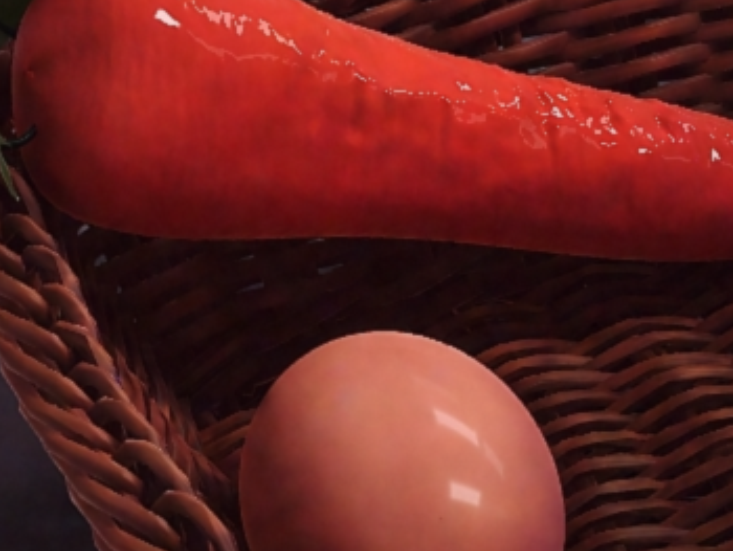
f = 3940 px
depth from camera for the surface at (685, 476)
The depth is 57.7 cm.
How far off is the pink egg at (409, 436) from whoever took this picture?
About 52.4 cm.
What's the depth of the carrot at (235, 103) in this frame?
The camera is 55.5 cm from the carrot at (235, 103).
